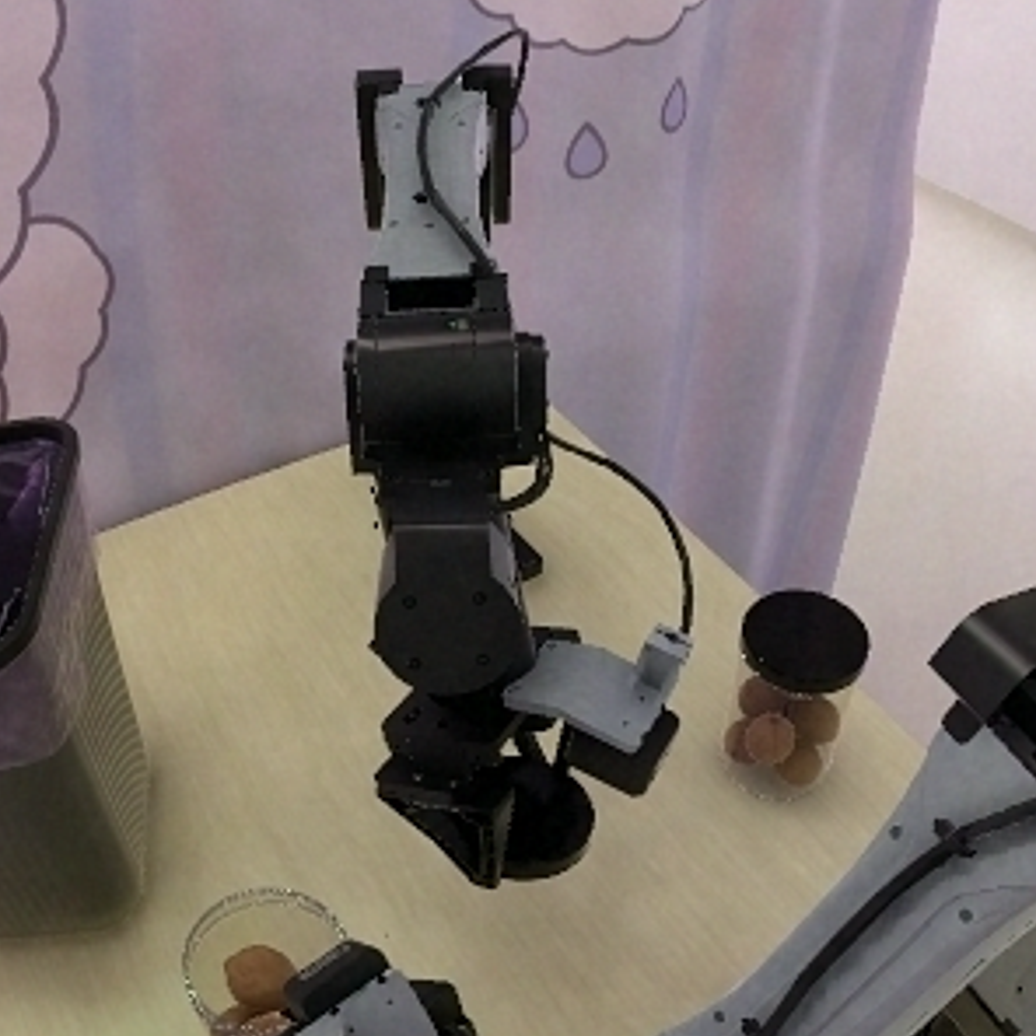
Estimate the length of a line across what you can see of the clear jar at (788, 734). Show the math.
Real span ≈ 8.0 cm
Edges: (725, 715), (835, 748)
Apparent span = √((835 − 725)² + (748 − 715)²) = 115 px
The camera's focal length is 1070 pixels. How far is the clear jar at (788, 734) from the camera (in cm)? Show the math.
Depth = focal length × real span ÷ apparent span = 1070 × 8.0 ÷ 115 = 74.4 cm
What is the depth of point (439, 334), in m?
0.43
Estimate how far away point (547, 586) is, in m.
0.91
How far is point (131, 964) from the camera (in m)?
0.62
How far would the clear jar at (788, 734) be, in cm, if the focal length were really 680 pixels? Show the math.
Depth = focal length × real span ÷ apparent span = 680 × 8.0 ÷ 115 = 47.3 cm
